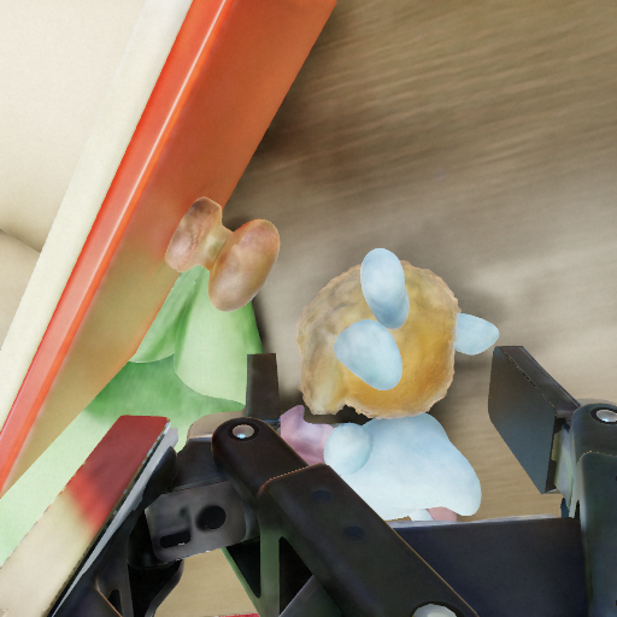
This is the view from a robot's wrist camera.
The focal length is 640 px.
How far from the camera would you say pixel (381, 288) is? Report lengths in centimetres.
Looks like 14.5 centimeters.
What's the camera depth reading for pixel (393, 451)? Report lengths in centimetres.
That's 17.6 centimeters.
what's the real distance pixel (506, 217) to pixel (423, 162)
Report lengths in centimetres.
Roughly 2.8 centimeters.
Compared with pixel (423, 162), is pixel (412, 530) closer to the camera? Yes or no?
Yes.
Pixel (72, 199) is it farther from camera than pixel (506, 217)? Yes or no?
No.
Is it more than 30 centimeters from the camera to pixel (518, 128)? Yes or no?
No.
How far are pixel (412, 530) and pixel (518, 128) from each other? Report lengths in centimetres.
Estimated: 11.7 centimeters.
